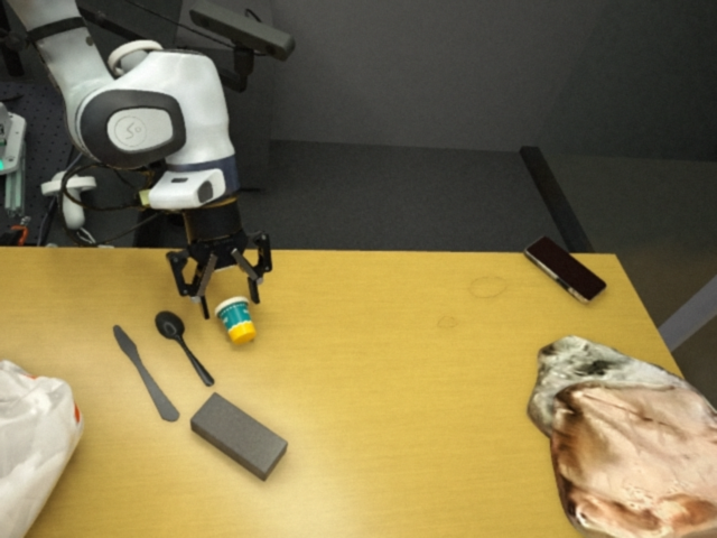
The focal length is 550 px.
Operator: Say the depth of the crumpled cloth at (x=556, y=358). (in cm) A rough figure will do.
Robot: It's roughly 89 cm from the lens.
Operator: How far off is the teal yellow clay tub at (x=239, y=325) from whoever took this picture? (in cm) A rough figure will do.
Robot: Roughly 79 cm.
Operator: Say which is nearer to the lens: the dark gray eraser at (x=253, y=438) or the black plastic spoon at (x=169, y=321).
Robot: That's the dark gray eraser.
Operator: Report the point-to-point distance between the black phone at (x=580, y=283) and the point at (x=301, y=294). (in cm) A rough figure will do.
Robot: About 52 cm.
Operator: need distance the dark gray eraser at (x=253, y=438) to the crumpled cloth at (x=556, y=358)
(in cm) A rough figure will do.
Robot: Looks like 50 cm.
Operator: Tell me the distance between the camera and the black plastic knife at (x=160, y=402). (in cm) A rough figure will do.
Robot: Approximately 74 cm.
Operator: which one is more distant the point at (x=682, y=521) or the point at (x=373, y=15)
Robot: The point at (x=373, y=15) is the more distant one.
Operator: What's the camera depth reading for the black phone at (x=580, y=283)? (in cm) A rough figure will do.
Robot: About 101 cm.
